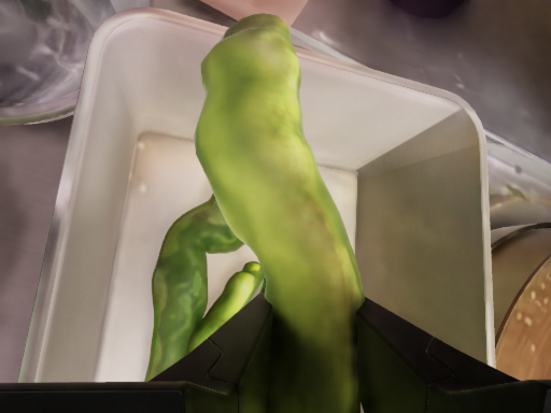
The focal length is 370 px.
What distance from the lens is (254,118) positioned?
0.10 meters

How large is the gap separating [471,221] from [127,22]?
232mm

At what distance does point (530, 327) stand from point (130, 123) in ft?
1.06

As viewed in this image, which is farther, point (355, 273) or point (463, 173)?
point (463, 173)

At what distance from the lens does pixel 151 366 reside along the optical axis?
0.26 meters

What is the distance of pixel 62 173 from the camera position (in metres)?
0.16

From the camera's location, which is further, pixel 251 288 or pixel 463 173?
pixel 251 288

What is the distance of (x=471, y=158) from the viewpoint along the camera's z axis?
9.74 inches

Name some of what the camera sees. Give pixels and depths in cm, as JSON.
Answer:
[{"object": "green pepper", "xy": [245, 155], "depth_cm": 9.3}]

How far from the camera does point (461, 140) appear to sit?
257 millimetres

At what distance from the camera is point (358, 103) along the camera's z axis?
0.25 meters

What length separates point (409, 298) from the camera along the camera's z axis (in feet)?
0.92

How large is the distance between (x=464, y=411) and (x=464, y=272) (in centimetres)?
21.4

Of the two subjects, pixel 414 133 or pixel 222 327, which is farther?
pixel 414 133

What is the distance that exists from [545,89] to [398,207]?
0.30 metres

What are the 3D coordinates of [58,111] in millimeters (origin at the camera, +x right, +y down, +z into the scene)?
(-133, -58, 227)

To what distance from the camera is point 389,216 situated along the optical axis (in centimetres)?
31.6

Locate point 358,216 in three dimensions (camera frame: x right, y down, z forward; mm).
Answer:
(80, 10, 357)
